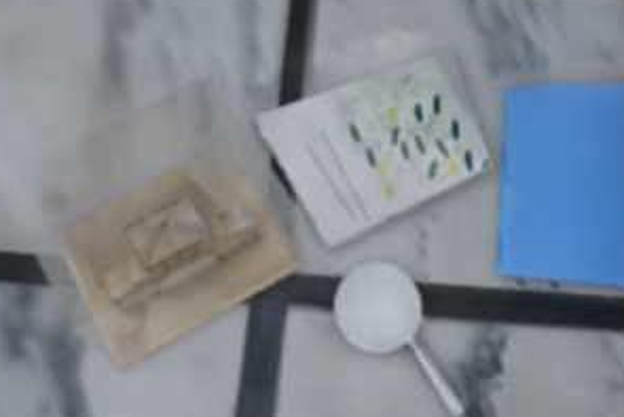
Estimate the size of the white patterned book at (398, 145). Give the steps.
True size ≈ 29.0 cm
Opposite edges: (290, 183), (475, 119)
Size in the image = √((475 - 290)² + (183 - 119)²) = 196 px
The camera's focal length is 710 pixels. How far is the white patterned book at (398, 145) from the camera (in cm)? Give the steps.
Depth = focal length · true size / size in the image = 710 · 29.0 / 196 = 105.1 cm
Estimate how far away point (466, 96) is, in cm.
105.9
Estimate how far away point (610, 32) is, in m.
1.124
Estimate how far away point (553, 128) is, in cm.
104.7
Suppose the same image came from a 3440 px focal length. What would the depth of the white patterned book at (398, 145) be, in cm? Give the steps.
Depth = focal length · true size / size in the image = 3440 · 29.0 / 196 = 509.0 cm
